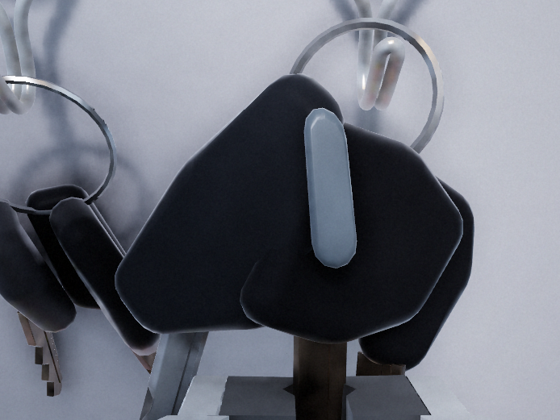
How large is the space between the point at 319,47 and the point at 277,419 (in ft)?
0.17

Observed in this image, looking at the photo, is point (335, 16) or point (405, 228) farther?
point (335, 16)

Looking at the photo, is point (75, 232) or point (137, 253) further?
point (75, 232)

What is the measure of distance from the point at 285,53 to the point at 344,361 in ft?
0.18

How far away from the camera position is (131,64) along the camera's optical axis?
0.11 meters

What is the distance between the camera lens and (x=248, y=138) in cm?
7.5

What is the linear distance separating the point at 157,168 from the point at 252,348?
2.30 inches

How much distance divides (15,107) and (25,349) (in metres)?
0.08

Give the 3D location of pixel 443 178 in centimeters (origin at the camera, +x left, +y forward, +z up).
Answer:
(-3.3, 12.1, 0.6)

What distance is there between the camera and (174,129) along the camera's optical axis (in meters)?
0.11

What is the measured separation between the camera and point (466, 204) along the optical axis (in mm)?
90

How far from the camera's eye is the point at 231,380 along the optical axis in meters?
0.08

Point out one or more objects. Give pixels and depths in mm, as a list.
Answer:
- car keys (6, 248): 100 mm

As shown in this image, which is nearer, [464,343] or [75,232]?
[75,232]

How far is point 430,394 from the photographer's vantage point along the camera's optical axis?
78 mm

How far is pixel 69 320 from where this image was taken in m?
0.12

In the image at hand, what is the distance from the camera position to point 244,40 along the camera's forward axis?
4.06 inches

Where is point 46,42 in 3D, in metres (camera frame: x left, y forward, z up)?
(0.041, 0.103, 0.029)
